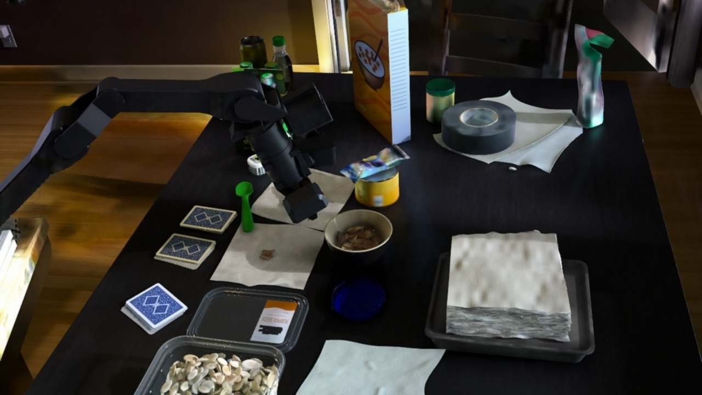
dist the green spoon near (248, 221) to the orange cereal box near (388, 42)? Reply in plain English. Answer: I'd say 0.44 m.
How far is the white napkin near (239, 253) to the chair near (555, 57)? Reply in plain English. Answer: I get 1.19 m.
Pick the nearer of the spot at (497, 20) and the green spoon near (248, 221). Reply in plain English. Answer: Pretty sure it's the green spoon near (248, 221).
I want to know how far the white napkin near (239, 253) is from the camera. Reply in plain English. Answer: It's about 1.30 m away.
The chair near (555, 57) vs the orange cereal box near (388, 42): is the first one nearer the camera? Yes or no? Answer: no
